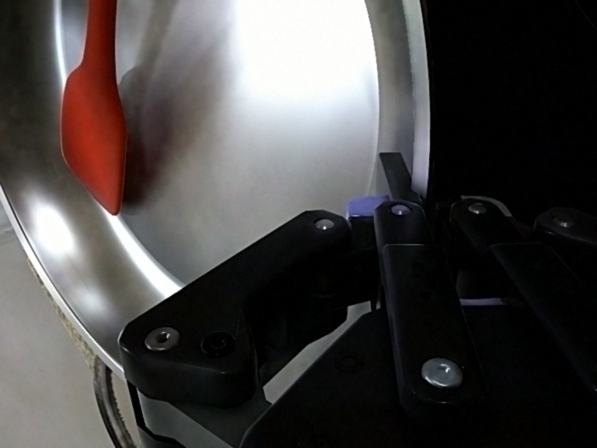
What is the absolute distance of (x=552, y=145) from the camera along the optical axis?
0.298 metres

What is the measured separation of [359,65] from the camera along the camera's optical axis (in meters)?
0.192

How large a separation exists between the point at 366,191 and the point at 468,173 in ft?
0.474

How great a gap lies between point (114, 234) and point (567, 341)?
1.003 ft

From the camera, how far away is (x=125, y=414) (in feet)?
2.458

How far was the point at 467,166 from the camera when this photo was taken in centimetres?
32.8

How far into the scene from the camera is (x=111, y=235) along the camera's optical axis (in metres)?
0.344

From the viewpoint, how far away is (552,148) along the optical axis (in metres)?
0.298

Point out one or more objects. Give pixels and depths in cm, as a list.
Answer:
- red spatula (80, 142): 30.8 cm

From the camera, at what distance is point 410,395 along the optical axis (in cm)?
7.6

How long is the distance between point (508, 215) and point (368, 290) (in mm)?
41

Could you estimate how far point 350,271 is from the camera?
125 millimetres

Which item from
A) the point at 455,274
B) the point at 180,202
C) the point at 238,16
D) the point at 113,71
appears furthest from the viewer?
the point at 180,202

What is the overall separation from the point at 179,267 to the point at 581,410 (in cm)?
25.9

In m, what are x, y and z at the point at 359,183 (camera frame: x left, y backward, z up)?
(-0.024, -0.209, 0.015)

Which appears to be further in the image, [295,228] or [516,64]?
[516,64]

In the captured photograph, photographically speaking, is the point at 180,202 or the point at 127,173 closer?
the point at 180,202

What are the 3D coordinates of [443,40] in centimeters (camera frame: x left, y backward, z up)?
(-8.4, -31.1, 10.6)
